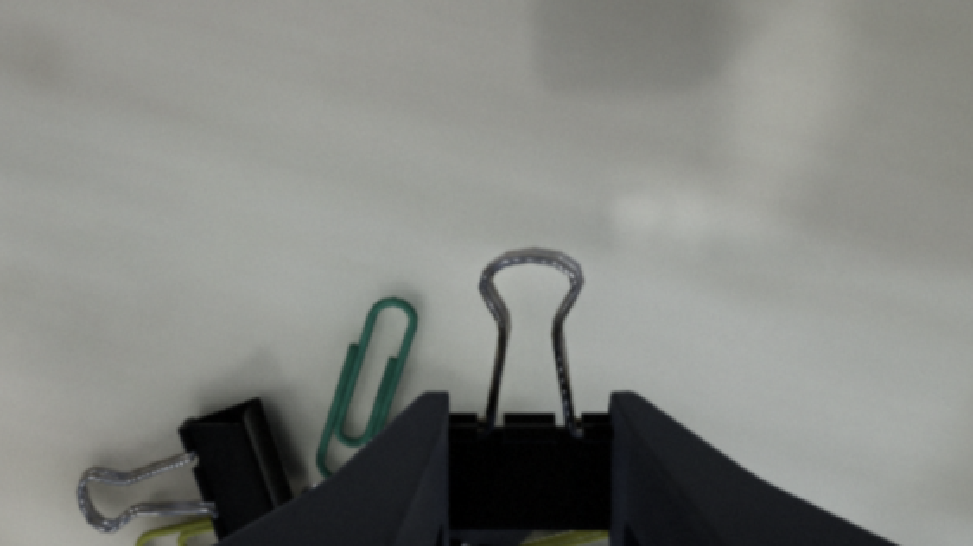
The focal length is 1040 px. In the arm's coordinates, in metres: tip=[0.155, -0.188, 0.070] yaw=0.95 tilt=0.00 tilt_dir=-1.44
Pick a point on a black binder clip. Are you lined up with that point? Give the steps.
Black binder clip: at (239, 451)
Going straight down, the gripper lands at: (520, 284)
Offset right in the picture ≈ -0.041 m
Offset up in the picture ≈ -0.022 m
Picture right, in the arm's axes = (cos(yaw), sin(yaw)) = (cos(0.95), sin(0.95)) = (0.582, 0.813)
Picture up, in the arm's axes = (-sin(yaw), cos(yaw)) = (-0.813, 0.582)
Move = offset right · picture right + offset up · picture up = -0.041 · (0.582, 0.813) + (-0.022) · (-0.813, 0.582) = (-0.006, -0.046) m
Target = tip + move = (0.155, -0.188) + (-0.006, -0.046) = (0.149, -0.234) m
Distance to move = √((-0.006)² + (-0.046)²) = 0.046 m
Lined up (within 0.02 m)? 0.046 ≥ 0.02, so no
